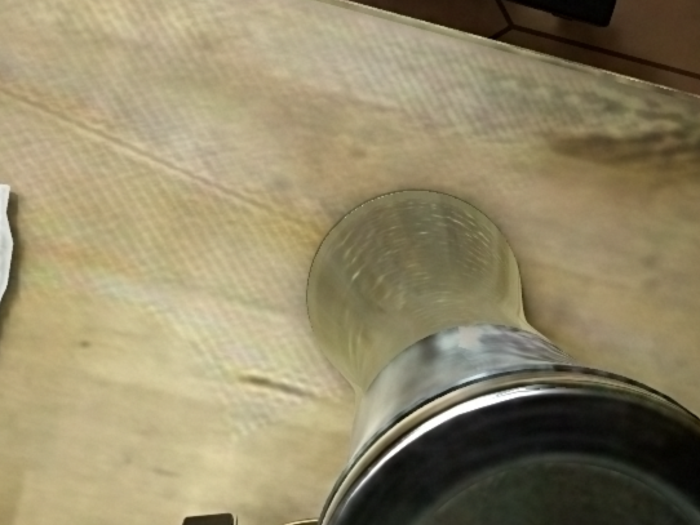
**Question:** distance camera the surface at column 291, row 198
Answer in a sentence.
**Answer:** The range from the camera to the surface at column 291, row 198 is 31.6 cm.

**Question:** Camera-wise, the surface at column 624, row 40 or the surface at column 447, row 431, which is closer? Answer in a sentence.
**Answer:** Between the surface at column 624, row 40 and the surface at column 447, row 431, the one more in the foreground is the surface at column 447, row 431.

**Question:** Does the surface at column 248, row 227 sit beyond the 50 cm mark from the camera?
**Answer:** No.

**Question:** If I'm looking through this camera, how far away is the surface at column 87, row 445? Answer in a sentence.
**Answer:** Measured from the camera, the surface at column 87, row 445 is 32.8 cm away.

**Question:** Where along the depth axis is the surface at column 275, row 352, counting from the camera? Answer in a sentence.
**Answer:** In camera coordinates, the surface at column 275, row 352 has a depth of 32.4 cm.

**Question:** how far is it the surface at column 447, row 431 to the surface at column 275, row 352
Answer in a sentence.
**Answer:** From the surface at column 447, row 431 to the surface at column 275, row 352 it is 19.6 cm.

**Question:** Check whether the distance from the camera to the surface at column 494, row 98 is below 50 cm.
**Answer:** Yes.

